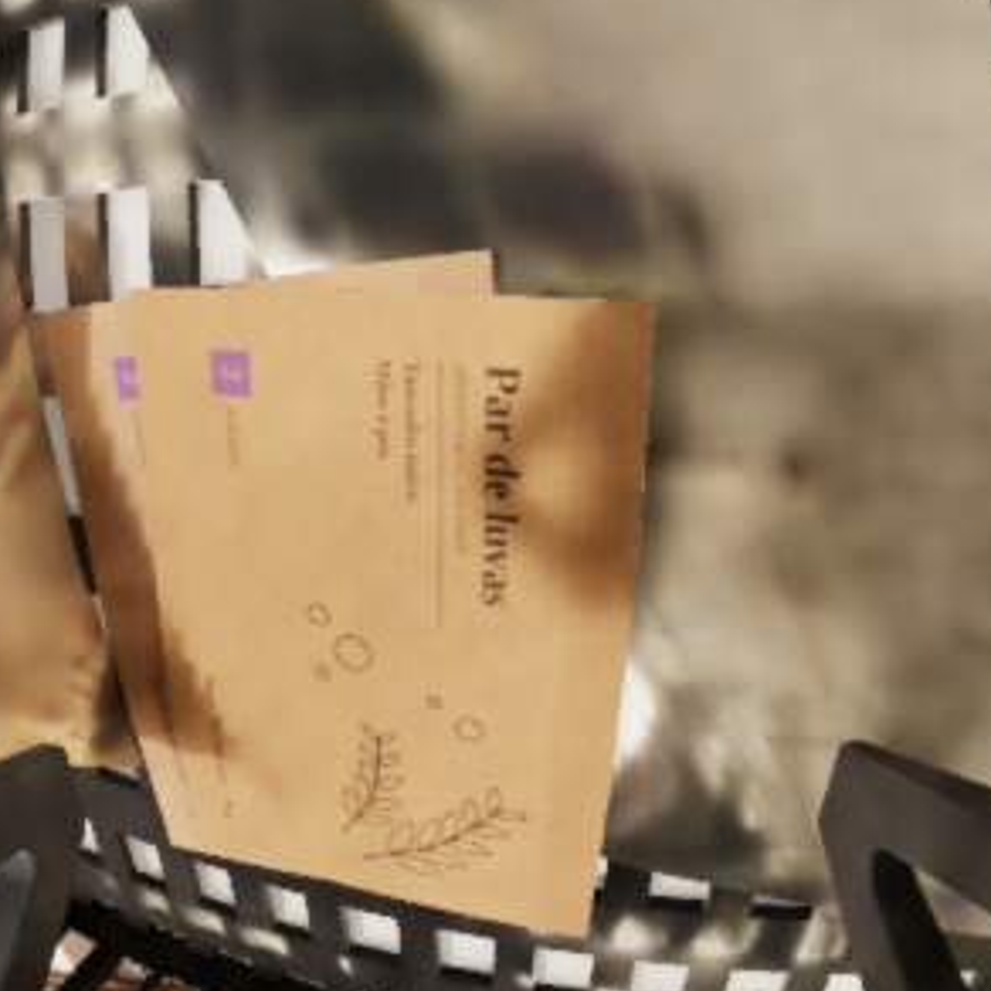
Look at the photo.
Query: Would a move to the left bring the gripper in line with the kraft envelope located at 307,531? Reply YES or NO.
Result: YES
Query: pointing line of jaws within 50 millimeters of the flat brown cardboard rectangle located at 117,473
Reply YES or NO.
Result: NO
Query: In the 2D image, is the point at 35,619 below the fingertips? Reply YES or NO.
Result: NO
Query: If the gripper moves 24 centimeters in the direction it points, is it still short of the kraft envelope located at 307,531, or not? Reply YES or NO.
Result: NO
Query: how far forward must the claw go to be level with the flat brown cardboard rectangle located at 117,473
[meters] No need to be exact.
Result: 0.12 meters
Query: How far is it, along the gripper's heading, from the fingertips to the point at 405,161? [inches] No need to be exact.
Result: 4 inches
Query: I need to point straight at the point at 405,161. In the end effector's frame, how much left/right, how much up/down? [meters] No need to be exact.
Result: 0.01 meters to the left / 0.08 meters up
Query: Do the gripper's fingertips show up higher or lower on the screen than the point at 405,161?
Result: lower
